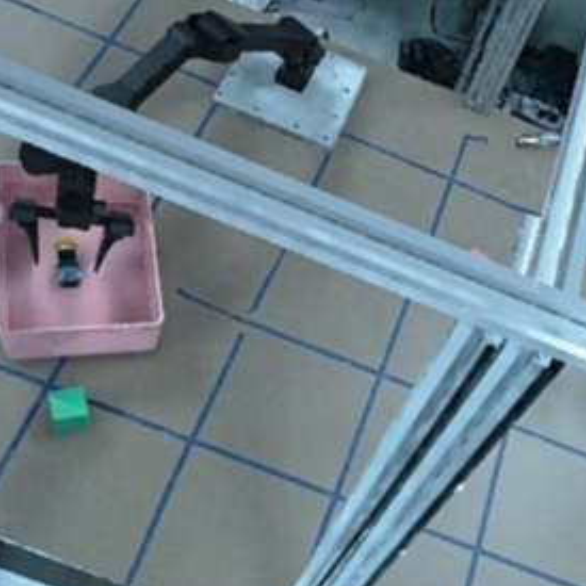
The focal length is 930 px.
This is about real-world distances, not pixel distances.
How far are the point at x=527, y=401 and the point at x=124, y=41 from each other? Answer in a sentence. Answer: The 3D distance between the point at x=527, y=401 and the point at x=124, y=41 comes to 1.51 metres.
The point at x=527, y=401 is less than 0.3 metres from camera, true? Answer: Nope
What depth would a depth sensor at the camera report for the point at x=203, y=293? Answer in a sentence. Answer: The depth at the point at x=203, y=293 is 1.63 metres.
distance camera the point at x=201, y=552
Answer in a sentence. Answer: Seen from the camera, the point at x=201, y=552 lies at a depth of 1.39 metres.
